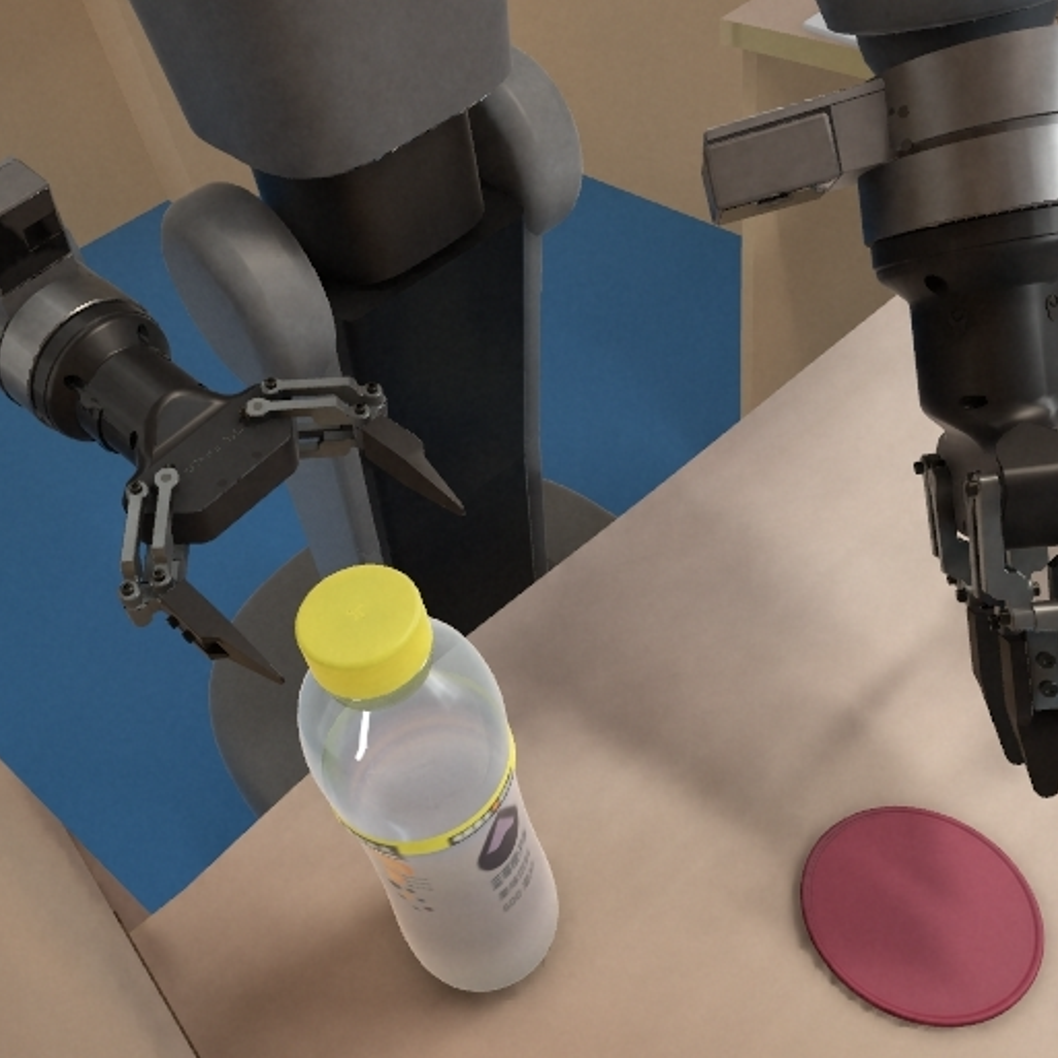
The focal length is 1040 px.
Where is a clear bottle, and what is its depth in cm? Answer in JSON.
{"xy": [479, 881], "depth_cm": 38.3}
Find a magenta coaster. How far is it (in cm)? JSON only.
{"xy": [939, 881], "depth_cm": 44.3}
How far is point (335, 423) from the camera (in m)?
0.468
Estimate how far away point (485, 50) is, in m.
0.581
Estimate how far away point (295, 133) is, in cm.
55.4
